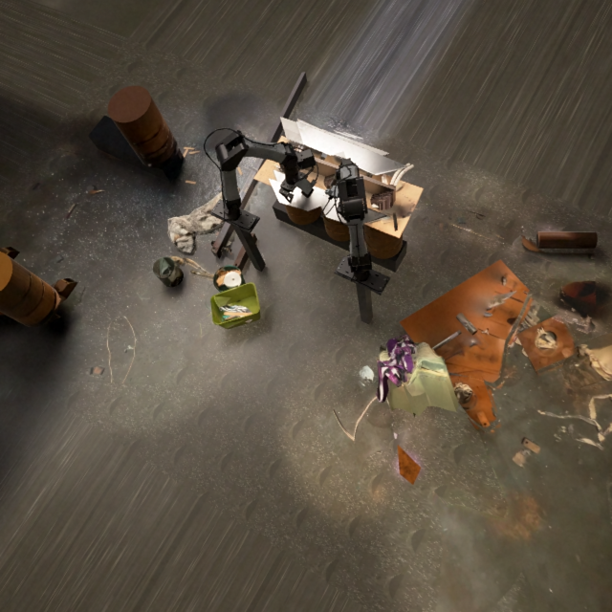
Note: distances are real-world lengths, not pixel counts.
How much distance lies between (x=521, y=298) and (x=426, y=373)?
2.332ft

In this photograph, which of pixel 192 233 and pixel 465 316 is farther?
pixel 192 233

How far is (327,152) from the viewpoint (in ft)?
7.887

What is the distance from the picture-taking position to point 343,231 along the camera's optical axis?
8.627 ft

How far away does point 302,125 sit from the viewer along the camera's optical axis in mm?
2475

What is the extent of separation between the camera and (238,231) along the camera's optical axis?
249.5cm

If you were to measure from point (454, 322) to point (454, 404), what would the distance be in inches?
19.65

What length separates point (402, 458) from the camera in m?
2.425

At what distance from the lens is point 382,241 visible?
98.38 inches

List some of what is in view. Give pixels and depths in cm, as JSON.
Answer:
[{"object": "grey metal sheet", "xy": [310, 133], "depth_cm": 245.4}, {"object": "lime green tub", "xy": [225, 299], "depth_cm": 276.5}, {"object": "grey-green cylindrical container", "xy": [176, 275], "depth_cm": 283.9}, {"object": "pale green container", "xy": [425, 390], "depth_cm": 224.1}]

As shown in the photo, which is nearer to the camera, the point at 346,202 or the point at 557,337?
the point at 346,202

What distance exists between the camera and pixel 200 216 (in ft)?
9.778

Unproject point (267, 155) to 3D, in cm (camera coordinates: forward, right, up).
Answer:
(208.7, -14.5, 56.2)

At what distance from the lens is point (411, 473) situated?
7.861 ft

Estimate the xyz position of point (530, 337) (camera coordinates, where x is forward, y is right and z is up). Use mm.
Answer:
(2529, 1014, -141)

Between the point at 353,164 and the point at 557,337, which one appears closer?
the point at 353,164

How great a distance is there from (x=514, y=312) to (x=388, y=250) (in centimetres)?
64.8

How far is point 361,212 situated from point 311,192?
45.5 cm
